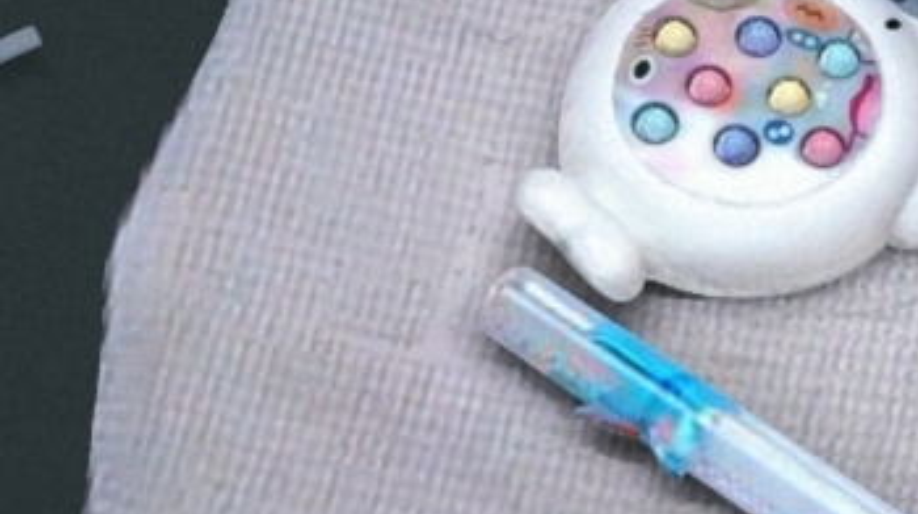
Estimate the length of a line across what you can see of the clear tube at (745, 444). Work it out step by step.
Physical size ≈ 4.3 cm
Opposite edges: (716, 490), (762, 419)
Apparent size = √((762 − 716)² + (490 − 419)²) = 85 px
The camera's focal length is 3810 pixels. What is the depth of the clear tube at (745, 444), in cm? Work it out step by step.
Distance from the camera = focal length × physical size / apparent size = 3810 × 4.3 / 85 = 192.7 cm
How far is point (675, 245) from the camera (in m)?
1.978
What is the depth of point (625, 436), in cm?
196.6
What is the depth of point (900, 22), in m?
2.047
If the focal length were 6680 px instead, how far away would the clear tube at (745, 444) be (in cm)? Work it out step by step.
Distance from the camera = focal length × physical size / apparent size = 6680 × 4.3 / 85 = 337.9 cm
